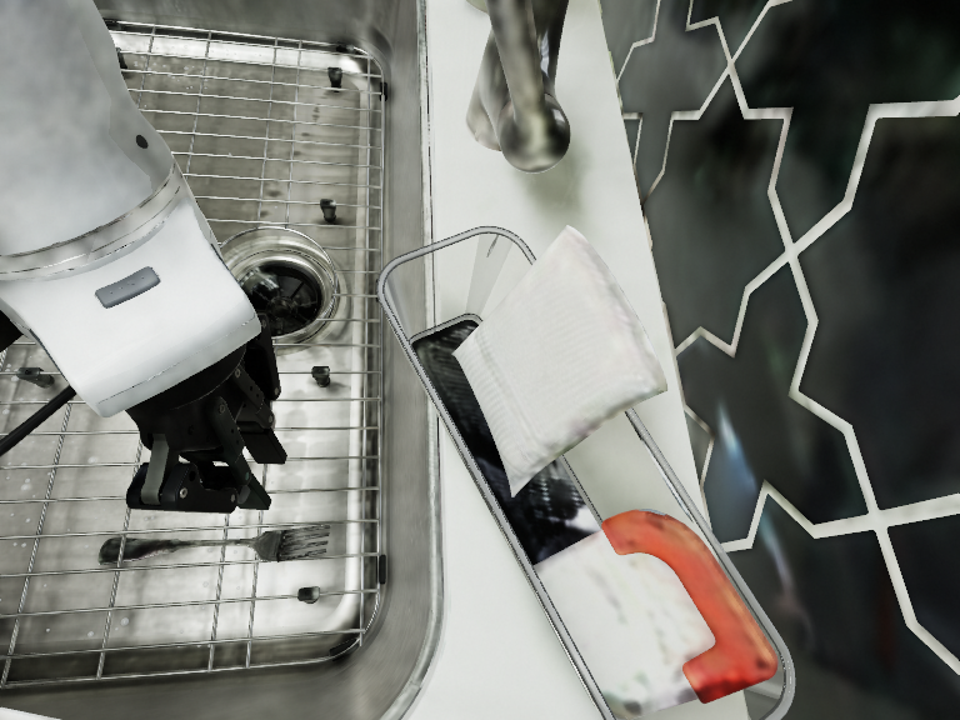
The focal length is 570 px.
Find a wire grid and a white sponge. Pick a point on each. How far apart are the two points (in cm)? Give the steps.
Wire grid: at (343, 49), depth ≈ 68.8 cm
White sponge: at (556, 346), depth ≈ 22.9 cm
Offset in the image plane ≈ 41.7 cm
Depth offset = 68.8 - 22.9 = 45.9 cm
Straight-line distance = sqrt(offset in the image plane^2 + depth offset^2) = sqrt(41.7^2 + 45.9^2) = 62.0 cm
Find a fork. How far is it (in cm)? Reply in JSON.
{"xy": [264, 543], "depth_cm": 45.8}
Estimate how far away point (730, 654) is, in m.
0.215
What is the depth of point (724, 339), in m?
0.280
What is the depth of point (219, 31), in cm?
66.3
